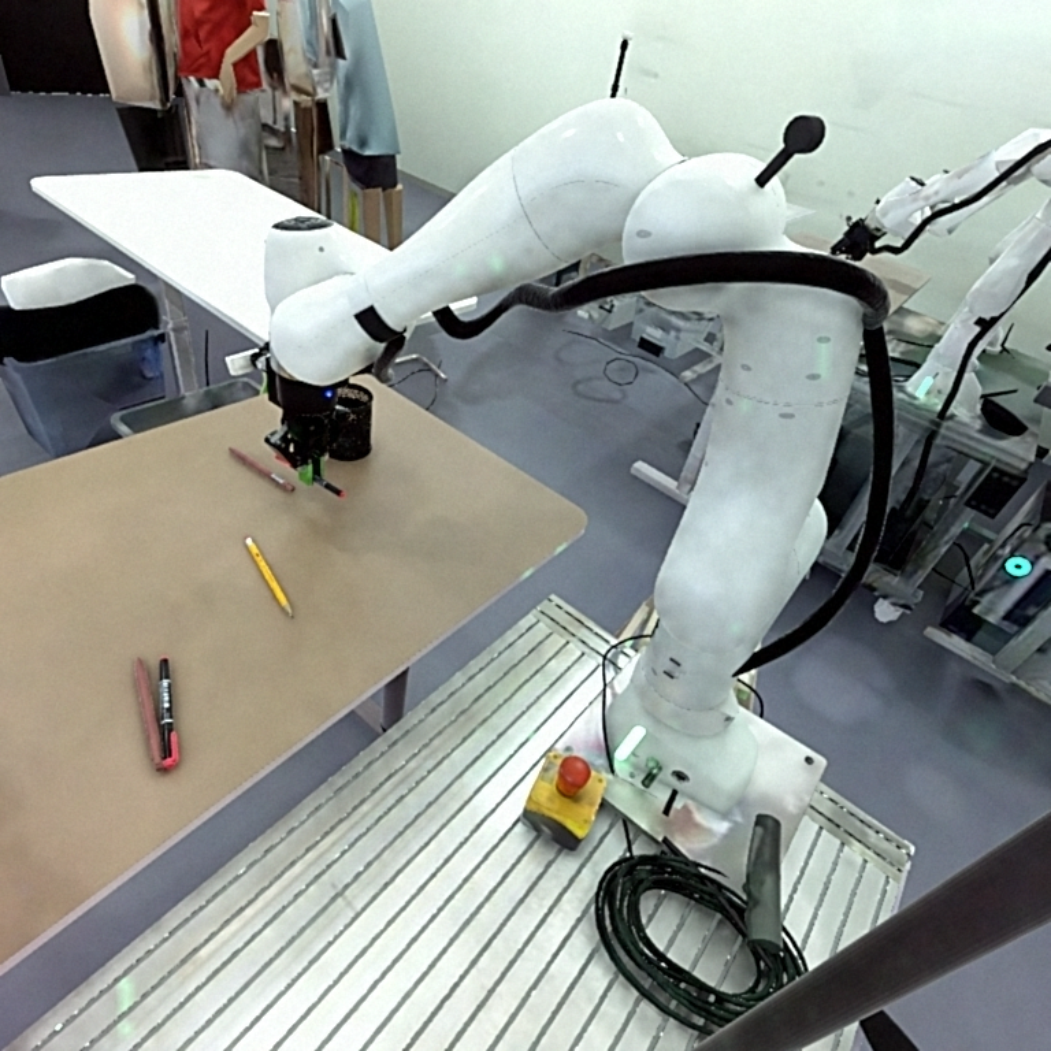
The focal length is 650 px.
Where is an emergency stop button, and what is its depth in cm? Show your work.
Location: (578, 788)
Edge pixels: (534, 784), (595, 813)
Size in the image = √((595 − 534)² + (813 − 784)²) = 68 px
Real size ≈ 7.7 cm
Distance = focal length × real size ÷ size in the image = 650 × 7.7 ÷ 68 = 73.6 cm
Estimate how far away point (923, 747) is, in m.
1.96
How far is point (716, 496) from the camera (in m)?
0.59
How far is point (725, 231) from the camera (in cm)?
45.0
